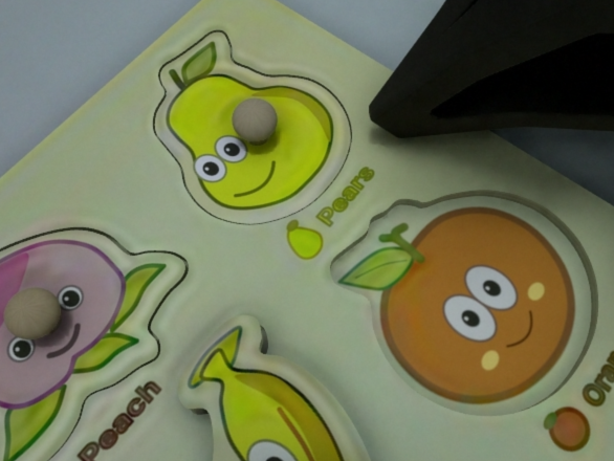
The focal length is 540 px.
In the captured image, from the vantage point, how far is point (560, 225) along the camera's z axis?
14.2 centimetres

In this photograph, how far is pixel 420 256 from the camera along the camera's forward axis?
141 millimetres

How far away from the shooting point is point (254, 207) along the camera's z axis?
0.143 metres

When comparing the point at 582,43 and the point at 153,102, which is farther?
the point at 153,102

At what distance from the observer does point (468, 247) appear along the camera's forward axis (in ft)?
0.464

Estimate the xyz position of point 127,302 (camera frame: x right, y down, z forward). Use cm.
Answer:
(-4.4, 1.8, 13.4)

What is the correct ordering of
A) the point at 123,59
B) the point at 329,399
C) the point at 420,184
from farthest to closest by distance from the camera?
the point at 123,59, the point at 420,184, the point at 329,399

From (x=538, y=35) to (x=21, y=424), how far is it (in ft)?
0.442

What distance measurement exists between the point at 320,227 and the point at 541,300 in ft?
0.192

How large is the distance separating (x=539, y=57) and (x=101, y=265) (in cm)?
12.0

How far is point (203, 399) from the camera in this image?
0.378 feet

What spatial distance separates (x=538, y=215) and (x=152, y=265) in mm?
102

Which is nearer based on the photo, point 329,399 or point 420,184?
point 329,399

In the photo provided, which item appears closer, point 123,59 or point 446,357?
point 446,357

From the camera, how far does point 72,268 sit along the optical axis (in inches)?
5.41

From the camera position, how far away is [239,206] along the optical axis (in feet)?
0.469

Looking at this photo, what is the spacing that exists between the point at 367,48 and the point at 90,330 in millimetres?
116

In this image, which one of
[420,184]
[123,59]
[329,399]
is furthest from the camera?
[123,59]

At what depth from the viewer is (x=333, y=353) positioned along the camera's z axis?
5.03 inches

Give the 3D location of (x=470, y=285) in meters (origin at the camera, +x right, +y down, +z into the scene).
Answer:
(0.042, 0.014, 0.137)

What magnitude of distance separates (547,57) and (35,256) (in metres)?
0.137

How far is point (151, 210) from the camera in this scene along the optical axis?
0.144 metres

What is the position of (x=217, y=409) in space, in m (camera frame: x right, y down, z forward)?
(-0.019, 0.038, 0.114)
